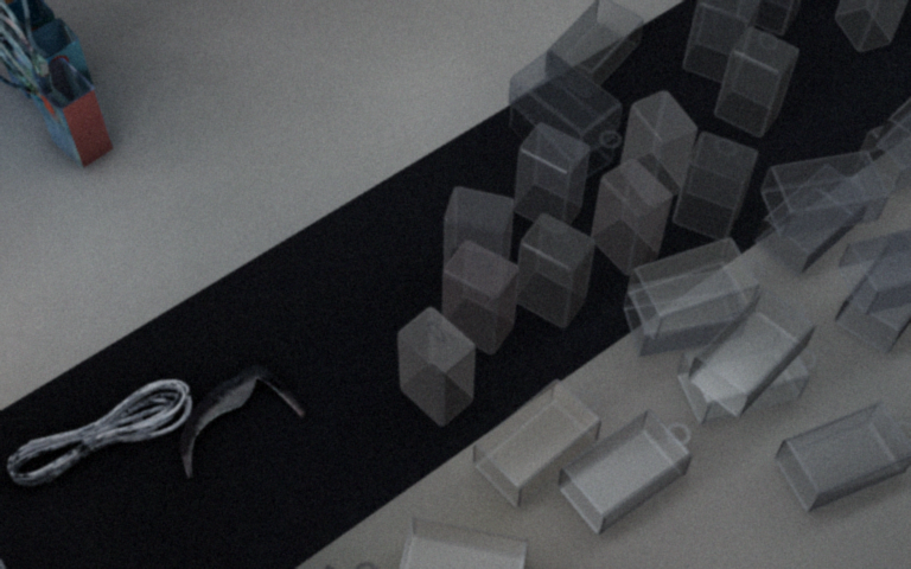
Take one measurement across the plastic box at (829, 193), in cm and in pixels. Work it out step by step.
True span ≈ 4.9 cm
Endpoints: (823, 157), (835, 227)
Span in the image = sqrt((835 - 823)^2 + (227 - 157)^2) = 71 px
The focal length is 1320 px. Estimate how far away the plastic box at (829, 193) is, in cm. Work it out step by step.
Distance from the camera = focal length * true span / span in the image = 1320 * 4.9 / 71 = 91.1 cm
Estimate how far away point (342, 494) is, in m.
0.85
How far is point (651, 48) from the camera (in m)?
1.06
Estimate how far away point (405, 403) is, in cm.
88.3
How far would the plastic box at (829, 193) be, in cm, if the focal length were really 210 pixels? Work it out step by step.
Distance from the camera = focal length * true span / span in the image = 210 * 4.9 / 71 = 14.5 cm
